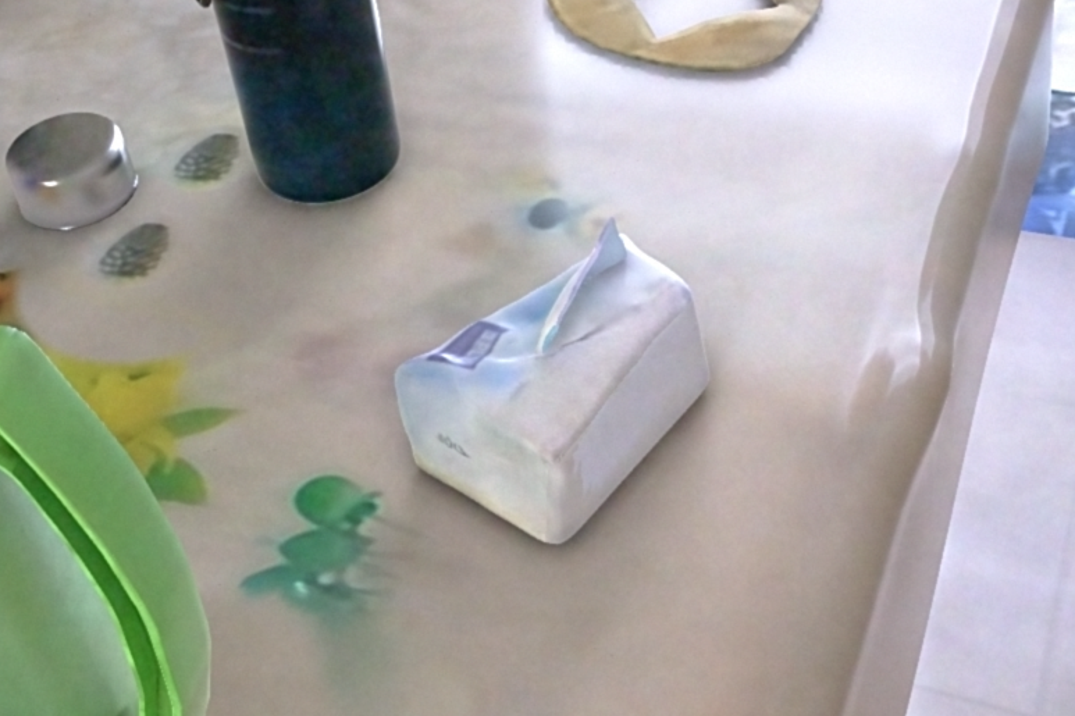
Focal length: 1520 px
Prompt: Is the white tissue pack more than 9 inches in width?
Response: no

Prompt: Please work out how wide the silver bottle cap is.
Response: 2.7 inches

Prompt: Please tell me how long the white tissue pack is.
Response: 5.3 inches

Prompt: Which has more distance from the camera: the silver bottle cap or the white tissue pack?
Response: the silver bottle cap

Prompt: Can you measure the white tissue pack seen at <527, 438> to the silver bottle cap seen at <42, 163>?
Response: 14.9 inches

